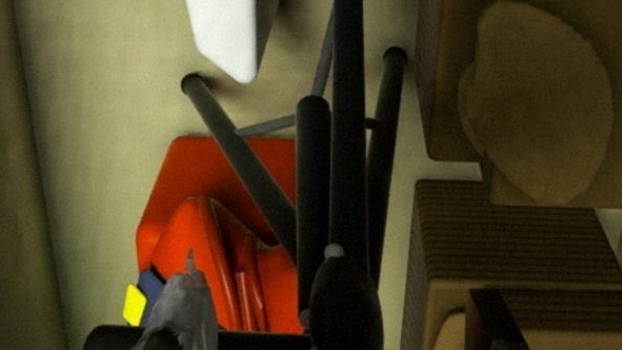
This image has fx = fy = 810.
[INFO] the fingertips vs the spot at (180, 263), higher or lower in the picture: lower
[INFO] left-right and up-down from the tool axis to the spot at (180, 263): left: 0.06 m / down: 0.04 m
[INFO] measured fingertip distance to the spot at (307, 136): 0.07 m
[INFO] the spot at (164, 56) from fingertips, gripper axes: left: 0.08 m / up: 0.04 m / forward: 0.22 m
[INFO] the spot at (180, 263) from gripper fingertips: 0.15 m
